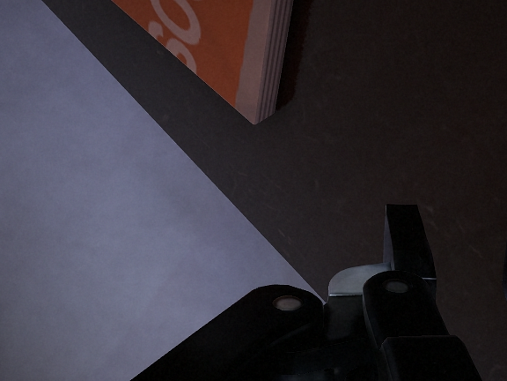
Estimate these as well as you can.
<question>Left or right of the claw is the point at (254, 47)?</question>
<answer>Left.</answer>
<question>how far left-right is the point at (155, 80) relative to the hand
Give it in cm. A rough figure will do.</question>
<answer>12 cm left.</answer>
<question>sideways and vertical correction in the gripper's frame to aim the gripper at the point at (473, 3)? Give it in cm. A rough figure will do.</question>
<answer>1 cm right and 5 cm up.</answer>
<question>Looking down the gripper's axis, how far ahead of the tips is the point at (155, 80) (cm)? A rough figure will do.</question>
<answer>Approx. 19 cm.</answer>
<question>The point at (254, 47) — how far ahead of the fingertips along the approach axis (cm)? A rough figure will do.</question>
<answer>Approx. 11 cm.</answer>
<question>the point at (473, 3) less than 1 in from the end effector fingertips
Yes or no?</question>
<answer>No.</answer>
